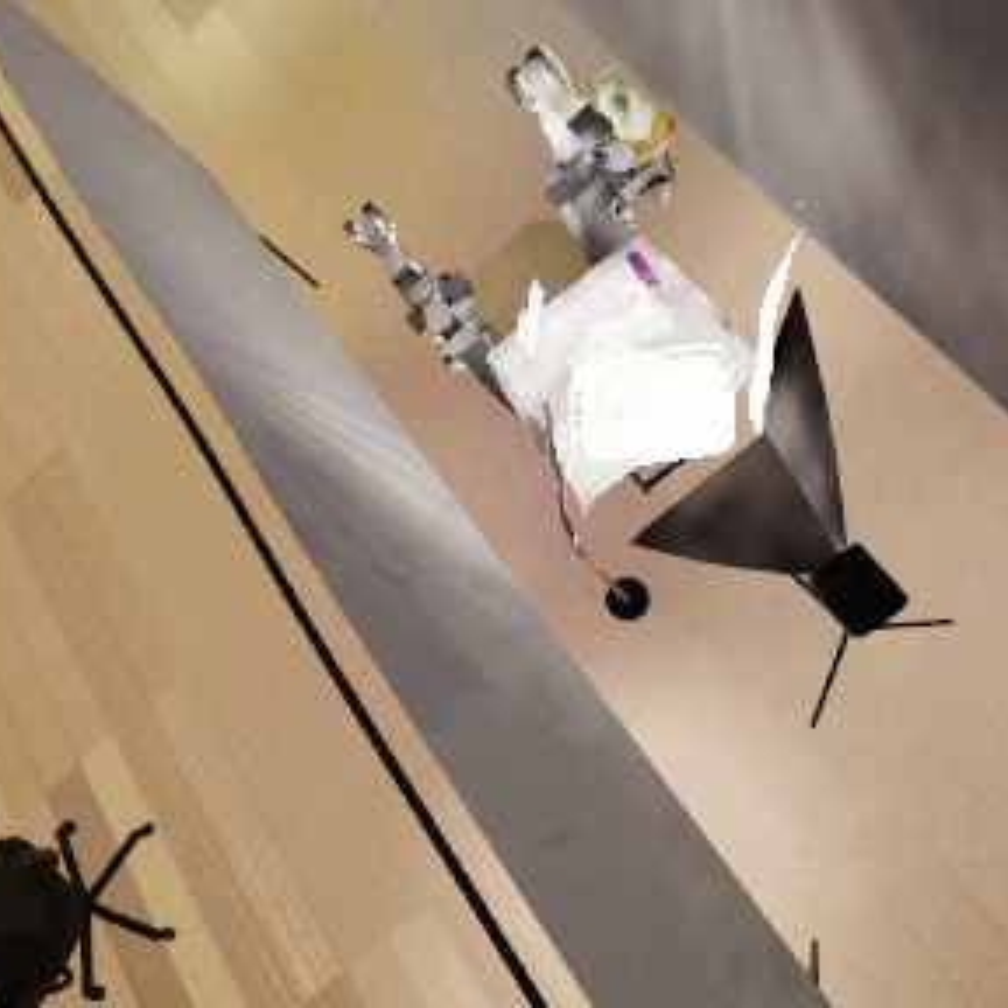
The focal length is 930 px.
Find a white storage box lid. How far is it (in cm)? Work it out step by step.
Position in the image: (649, 397)
Endpoints: (644, 354), (659, 461)
Apparent size = sqrt((659 - 644)^2 + (461 - 354)^2) = 108 px
True size: about 27.7 cm
Distance = focal length * true size / apparent size = 930 * 27.7 / 108 = 238.5 cm
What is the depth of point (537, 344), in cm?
242.0
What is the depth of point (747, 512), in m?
2.065
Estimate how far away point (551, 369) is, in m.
2.392
